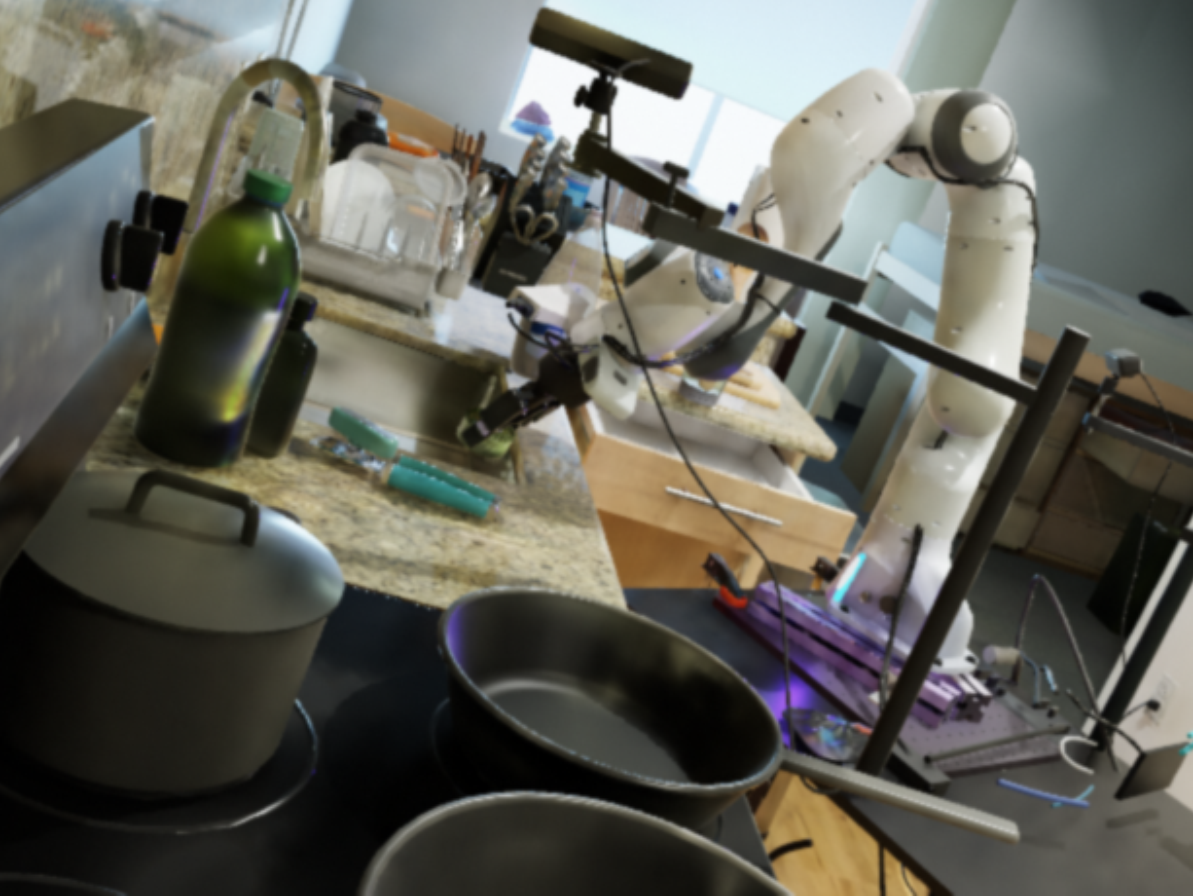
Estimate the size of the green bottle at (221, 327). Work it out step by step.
Actual size ≈ 26.4 cm
Opposite edges: (175, 463), (265, 200)
Size in pixels = √((265 - 175)² + (463 - 200)²) = 278 px
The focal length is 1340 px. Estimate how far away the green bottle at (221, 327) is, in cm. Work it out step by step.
Distance from the camera = focal length × actual size / size in pixels = 1340 × 26.4 / 278 = 127.3 cm
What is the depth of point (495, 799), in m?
0.750
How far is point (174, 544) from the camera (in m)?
0.801
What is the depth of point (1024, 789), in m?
1.503
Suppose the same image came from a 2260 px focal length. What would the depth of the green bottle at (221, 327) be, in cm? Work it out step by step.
Distance from the camera = focal length × actual size / size in pixels = 2260 × 26.4 / 278 = 214.6 cm
